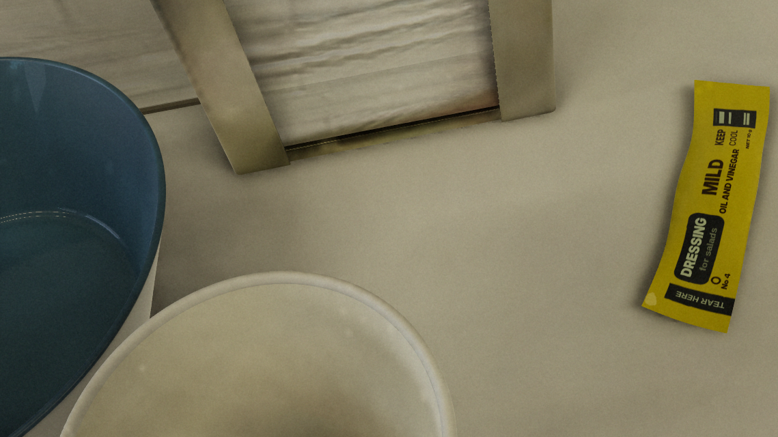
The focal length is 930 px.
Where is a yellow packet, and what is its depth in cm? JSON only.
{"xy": [707, 279], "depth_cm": 33.0}
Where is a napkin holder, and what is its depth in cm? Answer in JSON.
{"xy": [258, 147], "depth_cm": 38.0}
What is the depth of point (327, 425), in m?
0.27
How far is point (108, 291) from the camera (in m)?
0.36
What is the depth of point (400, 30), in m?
0.36
